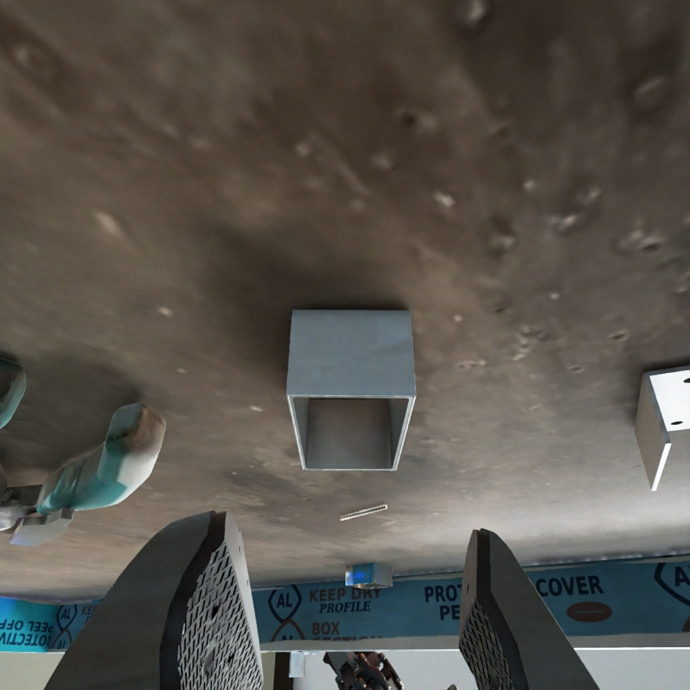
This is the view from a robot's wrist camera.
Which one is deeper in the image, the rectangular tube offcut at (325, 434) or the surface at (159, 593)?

the rectangular tube offcut at (325, 434)

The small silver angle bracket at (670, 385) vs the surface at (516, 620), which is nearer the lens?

the surface at (516, 620)

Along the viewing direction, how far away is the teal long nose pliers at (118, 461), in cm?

13.9 centimetres

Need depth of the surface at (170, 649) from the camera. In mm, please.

66 millimetres

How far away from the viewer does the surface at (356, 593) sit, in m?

0.433 metres

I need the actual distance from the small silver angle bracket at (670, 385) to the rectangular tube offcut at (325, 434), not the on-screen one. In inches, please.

3.6 inches

